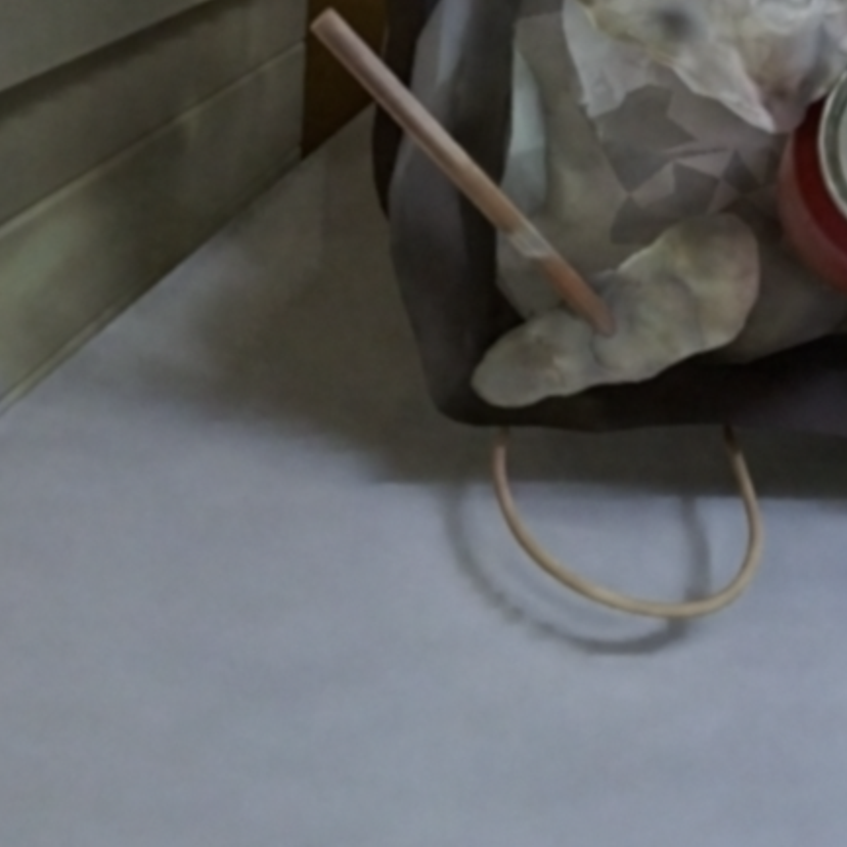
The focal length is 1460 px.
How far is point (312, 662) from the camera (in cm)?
37.1
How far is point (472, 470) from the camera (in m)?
0.477
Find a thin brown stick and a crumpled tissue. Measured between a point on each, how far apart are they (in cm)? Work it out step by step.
Thin brown stick: at (562, 274), depth ≈ 39.4 cm
Crumpled tissue: at (705, 284), depth ≈ 39.3 cm
Gap across the image ≈ 3.8 cm
Depth gap = 39.4 - 39.3 = 0.1 cm
Total distance = √(gap across the image² + depth gap²) = √(3.8² + 0.1²) = 3.8 cm
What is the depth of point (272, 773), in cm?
33.1
